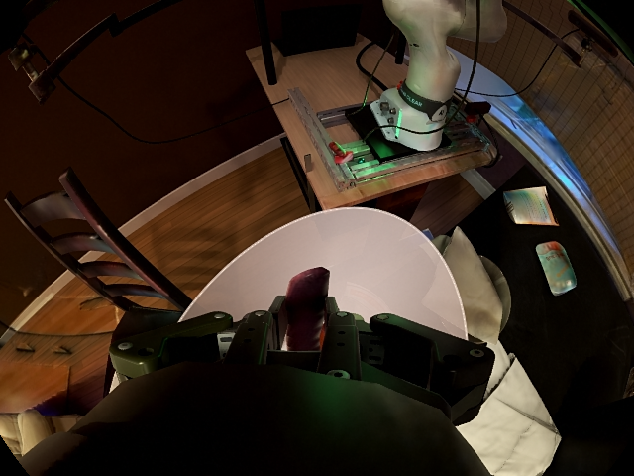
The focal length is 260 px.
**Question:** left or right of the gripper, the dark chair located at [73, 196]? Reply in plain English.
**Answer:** Going by the photo, left.

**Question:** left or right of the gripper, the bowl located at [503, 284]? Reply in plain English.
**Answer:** Going by the photo, right.

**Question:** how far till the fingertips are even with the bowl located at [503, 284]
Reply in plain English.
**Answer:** It's 0.236 m.

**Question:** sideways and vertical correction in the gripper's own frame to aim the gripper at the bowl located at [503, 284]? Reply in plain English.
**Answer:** Shift 0.366 m to the right and 0.054 m down.

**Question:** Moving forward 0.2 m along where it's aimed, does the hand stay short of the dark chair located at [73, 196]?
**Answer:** No.

